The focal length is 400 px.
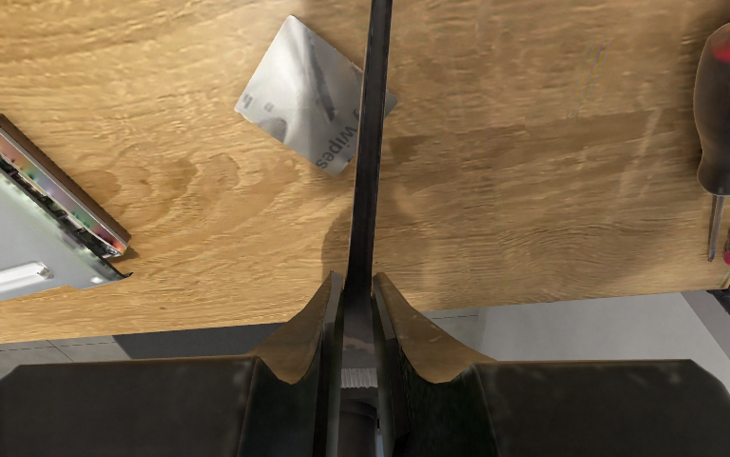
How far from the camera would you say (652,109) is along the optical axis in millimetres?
168

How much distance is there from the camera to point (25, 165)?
0.17 m

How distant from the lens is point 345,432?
1.048 feet

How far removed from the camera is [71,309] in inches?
10.16

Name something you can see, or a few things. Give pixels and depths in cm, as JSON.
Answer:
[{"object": "black long handled brush", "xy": [357, 355], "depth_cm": 17.2}, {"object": "silver dry wipes packet", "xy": [298, 71], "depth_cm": 15.1}]

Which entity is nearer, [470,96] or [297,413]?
[297,413]

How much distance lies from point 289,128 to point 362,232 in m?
0.07

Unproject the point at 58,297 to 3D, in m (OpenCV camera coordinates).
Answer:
(-0.192, 0.043, 0.249)

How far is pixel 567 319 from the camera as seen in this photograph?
0.78 metres

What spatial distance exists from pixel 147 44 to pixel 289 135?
6.0 centimetres

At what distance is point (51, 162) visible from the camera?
18.0 cm

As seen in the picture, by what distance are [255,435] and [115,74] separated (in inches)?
6.61

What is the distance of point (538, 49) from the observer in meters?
0.15

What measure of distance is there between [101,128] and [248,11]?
0.08m

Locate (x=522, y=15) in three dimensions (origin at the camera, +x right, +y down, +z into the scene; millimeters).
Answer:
(56, -76, 142)

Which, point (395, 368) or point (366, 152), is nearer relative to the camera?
point (395, 368)

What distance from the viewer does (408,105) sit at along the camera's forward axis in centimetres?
16.5

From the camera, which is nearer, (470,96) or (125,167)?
(470,96)
